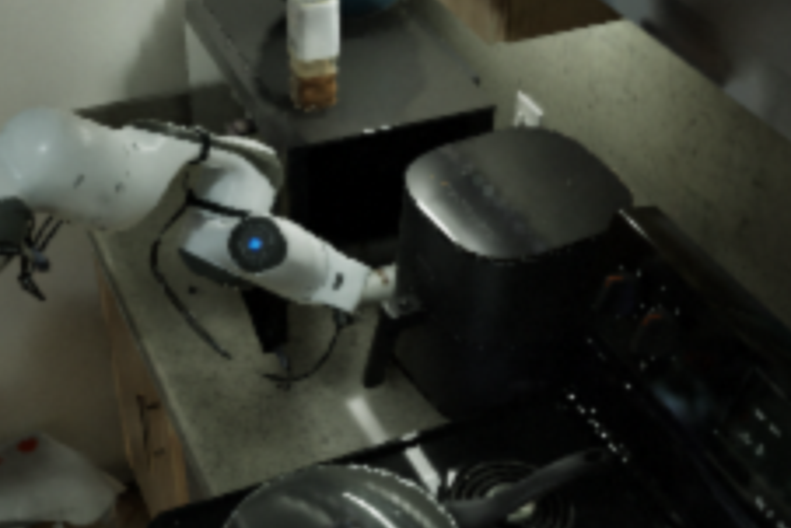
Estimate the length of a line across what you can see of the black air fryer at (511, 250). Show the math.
Physical span: about 24.3 cm
Edge pixels: (402, 213), (586, 276)
Span in the image = sqrt((586 - 402)^2 + (276 - 213)^2) = 194 px
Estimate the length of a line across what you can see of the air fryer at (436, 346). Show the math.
Physical span: about 22.0 cm
Edge pixels: (377, 325), (538, 383)
Span in the image = sqrt((538 - 377)^2 + (383 - 325)^2) = 171 px
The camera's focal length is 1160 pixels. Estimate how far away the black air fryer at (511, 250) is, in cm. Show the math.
Depth = focal length * physical span / span in the image = 1160 * 24.3 / 194 = 145.3 cm
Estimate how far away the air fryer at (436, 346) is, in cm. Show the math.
Depth = focal length * physical span / span in the image = 1160 * 22.0 / 171 = 149.2 cm
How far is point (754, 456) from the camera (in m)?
1.187
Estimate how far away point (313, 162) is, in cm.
158.1
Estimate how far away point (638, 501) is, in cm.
137.8
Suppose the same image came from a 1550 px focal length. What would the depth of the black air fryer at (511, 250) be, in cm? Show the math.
Depth = focal length * physical span / span in the image = 1550 * 24.3 / 194 = 194.1 cm
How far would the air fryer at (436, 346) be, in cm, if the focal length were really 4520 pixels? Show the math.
Depth = focal length * physical span / span in the image = 4520 * 22.0 / 171 = 581.5 cm
